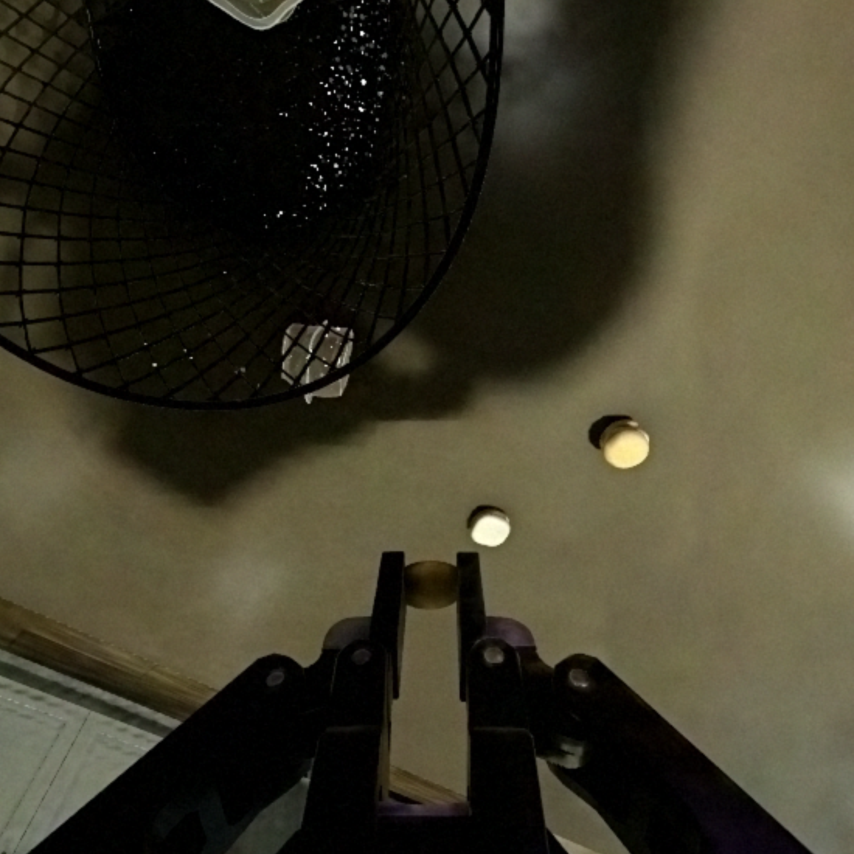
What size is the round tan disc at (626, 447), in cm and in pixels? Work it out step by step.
Physical size ≈ 2.3 cm
Endpoints: (610, 464), (641, 433)
Size in the image = √((641 - 610)² + (464 - 433)²) = 44 px
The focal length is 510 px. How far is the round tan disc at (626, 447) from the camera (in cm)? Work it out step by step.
Distance = focal length × physical size / size in the image = 510 × 2.3 / 44 = 26.7 cm
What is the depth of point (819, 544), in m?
0.35
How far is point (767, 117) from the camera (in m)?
0.21
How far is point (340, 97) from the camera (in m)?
0.20
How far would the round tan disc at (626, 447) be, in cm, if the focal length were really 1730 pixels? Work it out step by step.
Distance = focal length × physical size / size in the image = 1730 × 2.3 / 44 = 90.4 cm
